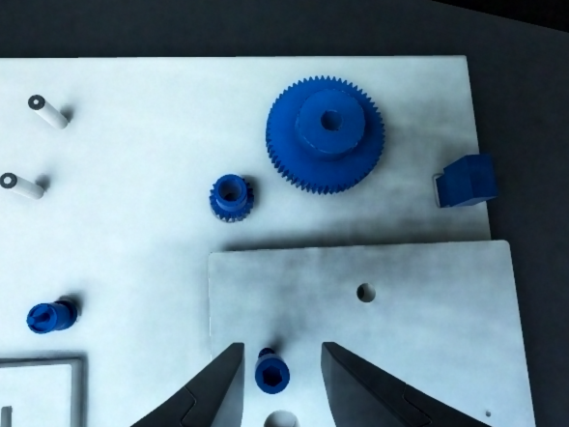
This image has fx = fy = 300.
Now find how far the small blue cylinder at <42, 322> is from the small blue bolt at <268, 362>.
approx 4.0 in
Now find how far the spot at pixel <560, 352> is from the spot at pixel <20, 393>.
approx 10.8 in
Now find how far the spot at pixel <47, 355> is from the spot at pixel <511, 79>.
approx 11.9 in
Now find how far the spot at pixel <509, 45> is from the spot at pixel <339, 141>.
approx 5.7 in
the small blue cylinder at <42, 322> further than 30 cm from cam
no
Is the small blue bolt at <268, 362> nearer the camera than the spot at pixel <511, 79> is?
yes
